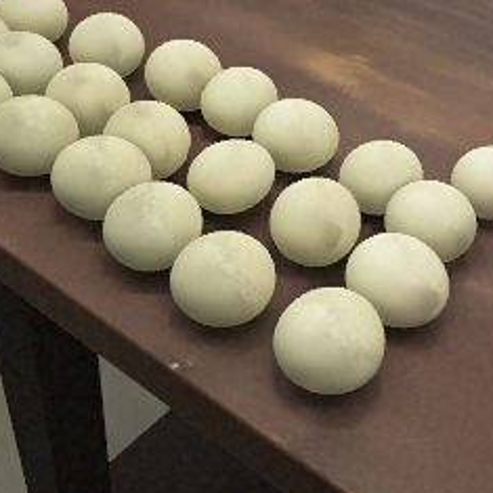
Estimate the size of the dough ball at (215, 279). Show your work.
Physical size ≈ 5.6 cm
Endpoints: (170, 279), (274, 279)
Size in the image = 274 − 170 = 104 px
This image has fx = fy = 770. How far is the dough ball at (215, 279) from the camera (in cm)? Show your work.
Distance from the camera = focal length × physical size ÷ size in the image = 770 × 5.6 ÷ 104 = 41.5 cm
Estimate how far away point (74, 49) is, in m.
0.582
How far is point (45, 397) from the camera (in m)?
0.747
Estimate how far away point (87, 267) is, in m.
0.451
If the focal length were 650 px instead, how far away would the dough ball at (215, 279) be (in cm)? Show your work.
Distance from the camera = focal length × physical size ÷ size in the image = 650 × 5.6 ÷ 104 = 35.0 cm
